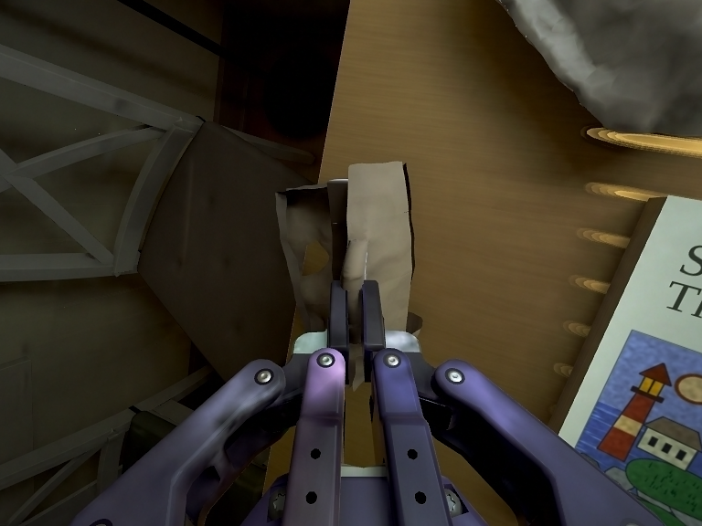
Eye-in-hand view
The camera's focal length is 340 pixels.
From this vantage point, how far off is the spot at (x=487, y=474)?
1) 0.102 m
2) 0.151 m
1)
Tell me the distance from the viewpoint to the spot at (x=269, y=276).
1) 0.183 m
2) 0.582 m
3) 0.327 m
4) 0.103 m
2)
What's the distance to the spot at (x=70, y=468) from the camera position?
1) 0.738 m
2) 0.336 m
1)
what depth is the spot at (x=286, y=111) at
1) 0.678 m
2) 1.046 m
2)
